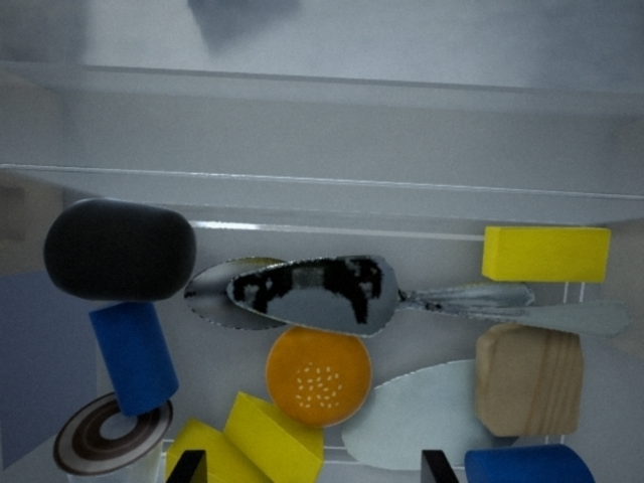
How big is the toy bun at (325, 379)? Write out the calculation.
Physical size: about 6.0 cm
Edge pixels: (265, 368), (370, 388)
Size in pixels = sqrt((370 - 265)^2 + (388 - 368)^2) = 107 px
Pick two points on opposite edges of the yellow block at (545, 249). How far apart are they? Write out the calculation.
Physical size: about 2.9 cm
Edge pixels: (545, 281), (546, 227)
Size in pixels = sqrt((546 - 545)^2 + (281 - 227)^2) = 54 px
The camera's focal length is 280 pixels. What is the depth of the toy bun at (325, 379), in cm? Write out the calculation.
Depth = focal length * physical size / size in pixels = 280 * 6.0 / 107 = 15.7 cm
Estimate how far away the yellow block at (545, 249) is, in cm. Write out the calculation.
Depth = focal length * physical size / size in pixels = 280 * 2.9 / 54 = 15.0 cm
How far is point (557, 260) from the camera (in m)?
0.148
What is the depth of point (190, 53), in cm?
16.0
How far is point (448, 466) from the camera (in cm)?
8.9
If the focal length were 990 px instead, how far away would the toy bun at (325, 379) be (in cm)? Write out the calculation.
Depth = focal length * physical size / size in pixels = 990 * 6.0 / 107 = 55.5 cm
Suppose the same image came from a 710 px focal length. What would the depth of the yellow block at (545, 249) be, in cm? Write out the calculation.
Depth = focal length * physical size / size in pixels = 710 * 2.9 / 54 = 38.1 cm
